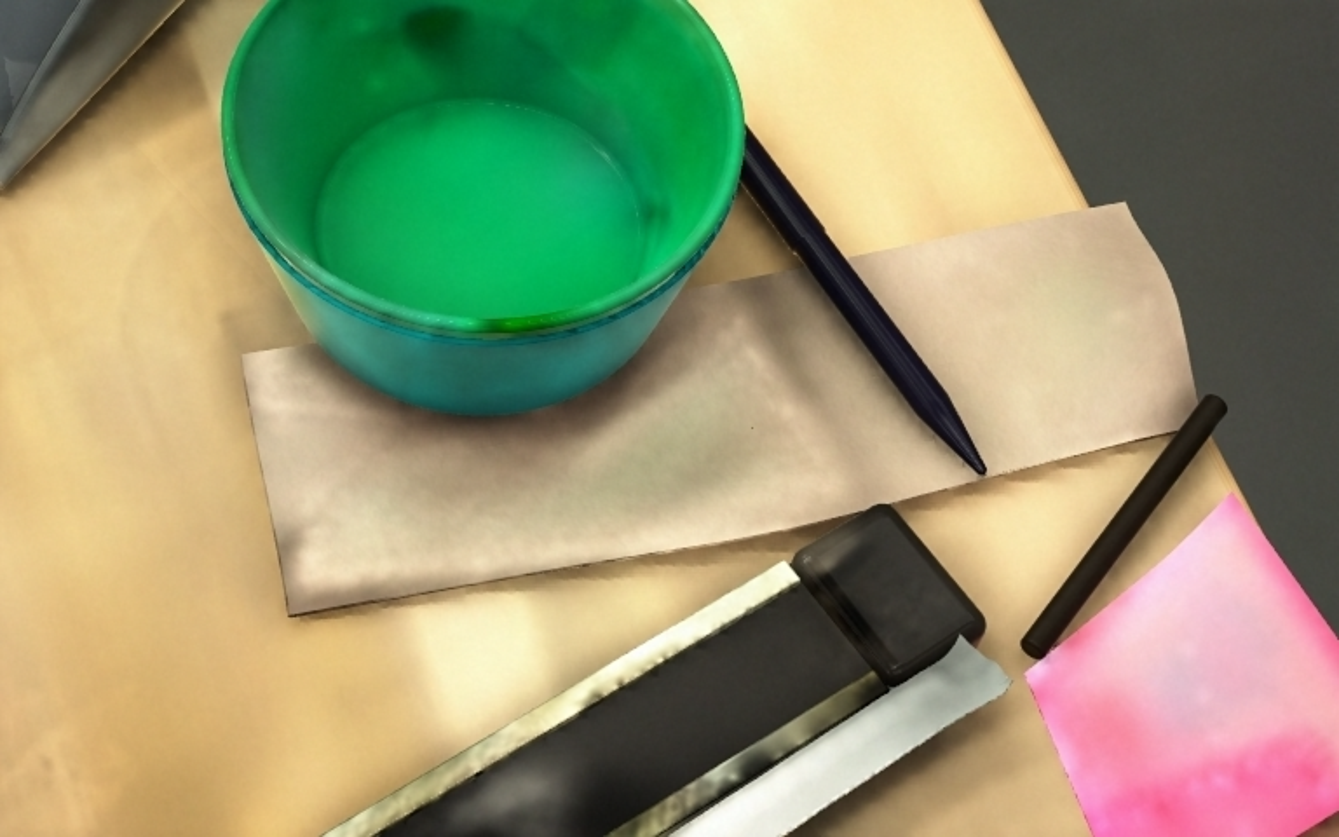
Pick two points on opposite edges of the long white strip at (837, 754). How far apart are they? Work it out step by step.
Actual span ≈ 1.4 cm
Edges: (824, 734), (859, 785)
Apparent span = √((859 − 824)² + (785 − 734)²) = 62 px
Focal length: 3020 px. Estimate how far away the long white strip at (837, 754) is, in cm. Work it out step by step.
Depth = focal length × actual span ÷ apparent span = 3020 × 1.4 ÷ 62 = 68.2 cm
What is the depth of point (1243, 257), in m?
1.99
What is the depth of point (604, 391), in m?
0.72
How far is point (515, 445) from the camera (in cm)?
71.0
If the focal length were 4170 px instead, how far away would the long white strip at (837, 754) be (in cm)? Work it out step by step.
Depth = focal length × actual span ÷ apparent span = 4170 × 1.4 ÷ 62 = 94.2 cm
